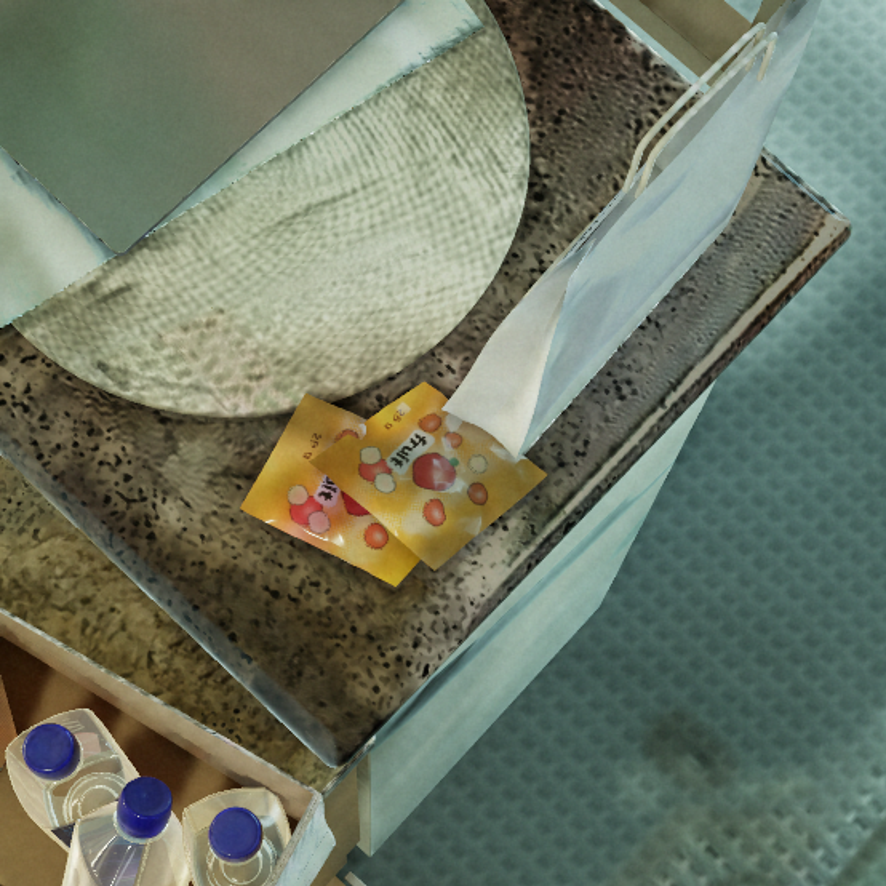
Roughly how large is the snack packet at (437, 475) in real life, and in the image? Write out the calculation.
True span ≈ 10.0 cm
Edge pixels: (370, 417), (491, 522)
Span in the image = sqrt((491 - 370)^2 + (522 - 417)^2) = 160 px
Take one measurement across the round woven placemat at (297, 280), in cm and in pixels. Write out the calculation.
True span ≈ 32.1 cm
Edge pixels: (129, 400), (527, 119)
Span in the image = sqrt((527 - 129)^2 + (400 - 119)^2) = 487 px
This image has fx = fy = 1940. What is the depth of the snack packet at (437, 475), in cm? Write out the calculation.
Depth = focal length * true span / span in the image = 1940 * 10.0 / 160 = 121.2 cm
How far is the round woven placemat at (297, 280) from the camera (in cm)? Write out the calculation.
Depth = focal length * true span / span in the image = 1940 * 32.1 / 487 = 127.9 cm
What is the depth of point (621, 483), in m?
1.44
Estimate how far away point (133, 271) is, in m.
1.23
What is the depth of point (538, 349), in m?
1.10
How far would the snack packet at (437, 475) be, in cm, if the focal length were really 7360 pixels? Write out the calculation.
Depth = focal length * true span / span in the image = 7360 * 10.0 / 160 = 460.0 cm
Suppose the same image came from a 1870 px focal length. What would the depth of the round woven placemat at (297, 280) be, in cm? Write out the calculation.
Depth = focal length * true span / span in the image = 1870 * 32.1 / 487 = 123.3 cm
